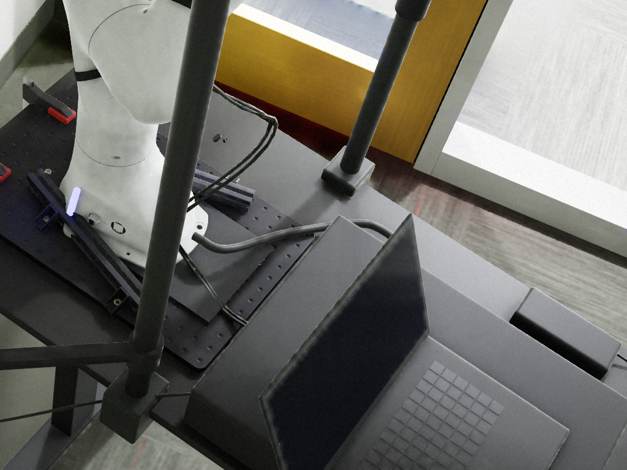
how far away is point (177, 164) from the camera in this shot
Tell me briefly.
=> That's 1.19 metres.
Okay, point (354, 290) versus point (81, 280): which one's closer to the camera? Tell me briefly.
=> I'd say point (354, 290).
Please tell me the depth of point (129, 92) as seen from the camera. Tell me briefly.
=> I'd estimate 1.45 metres.
